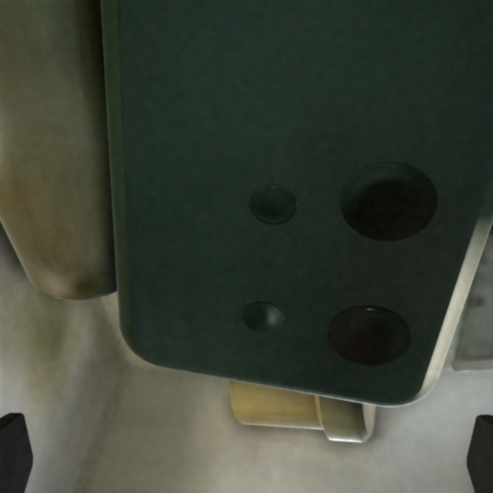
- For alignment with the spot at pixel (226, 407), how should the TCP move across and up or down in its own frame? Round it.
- In the gripper's own frame, pointing the fingers straight at the spot at pixel (226, 407) calls for a shift of 1 centimeter left and 5 centimeters down.
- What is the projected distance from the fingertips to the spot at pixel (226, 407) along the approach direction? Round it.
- 6 centimeters.
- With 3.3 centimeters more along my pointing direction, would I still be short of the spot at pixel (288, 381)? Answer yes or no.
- No.
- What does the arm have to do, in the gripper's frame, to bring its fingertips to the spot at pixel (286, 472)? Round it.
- 1 centimeter right, then 5 centimeters down, then 4 centimeters forward.
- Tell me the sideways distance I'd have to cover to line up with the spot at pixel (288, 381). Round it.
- 1 centimeter right.
